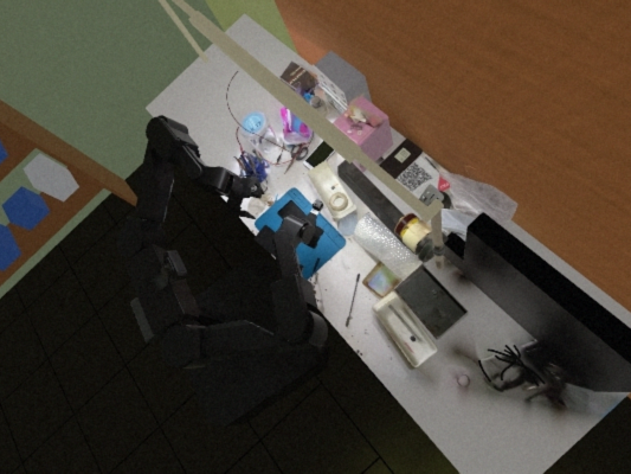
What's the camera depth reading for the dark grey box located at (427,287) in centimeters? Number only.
130
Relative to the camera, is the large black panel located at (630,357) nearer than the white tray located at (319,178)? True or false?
True
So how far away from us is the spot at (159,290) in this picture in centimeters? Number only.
127
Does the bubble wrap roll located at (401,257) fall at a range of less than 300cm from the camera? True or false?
True
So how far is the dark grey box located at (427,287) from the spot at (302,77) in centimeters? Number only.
94
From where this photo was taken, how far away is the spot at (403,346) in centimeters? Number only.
132
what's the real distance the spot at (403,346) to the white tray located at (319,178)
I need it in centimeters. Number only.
64
